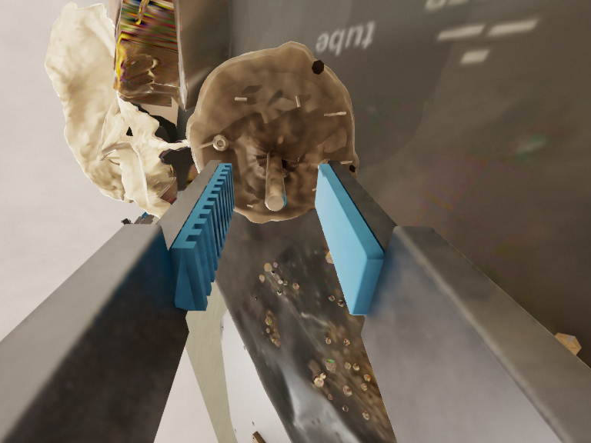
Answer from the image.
**Question:** Compare the surface at x=306, y=362 with the crumpled beige cloth at pixel x=88, y=53: which one is closer to the camera?
**Answer:** The surface at x=306, y=362.

**Question:** How far from the camera would you say the surface at x=440, y=17 is?
**Answer:** Around 115 mm.

**Question:** Tell me which of the surface at x=581, y=330 and the surface at x=363, y=14 sits nearer to the lens.
**Answer:** The surface at x=581, y=330.

